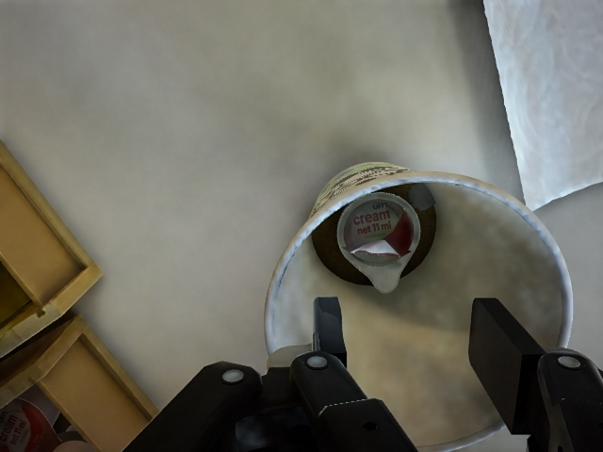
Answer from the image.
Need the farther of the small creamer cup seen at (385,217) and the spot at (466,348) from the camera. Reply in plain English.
It would be the small creamer cup seen at (385,217).
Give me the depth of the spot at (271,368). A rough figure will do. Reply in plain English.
Estimated at 13 cm.
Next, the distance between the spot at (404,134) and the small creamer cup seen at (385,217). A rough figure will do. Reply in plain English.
It's about 4 cm.
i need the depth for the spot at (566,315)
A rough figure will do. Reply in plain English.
Depth: 15 cm.
